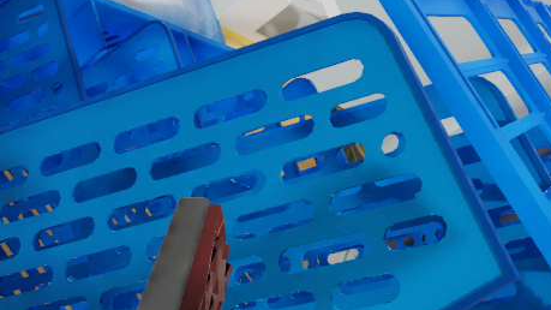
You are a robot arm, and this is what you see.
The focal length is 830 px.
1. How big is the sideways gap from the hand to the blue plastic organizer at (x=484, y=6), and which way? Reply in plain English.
To line the gripper up with the blue plastic organizer, it needs to move 33mm right.
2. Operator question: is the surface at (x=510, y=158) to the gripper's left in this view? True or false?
False
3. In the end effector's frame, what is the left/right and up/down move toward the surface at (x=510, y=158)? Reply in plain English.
In gripper coordinates, pointing the fingers straight at the surface at (x=510, y=158) calls for a shift of 30mm right and 35mm down.
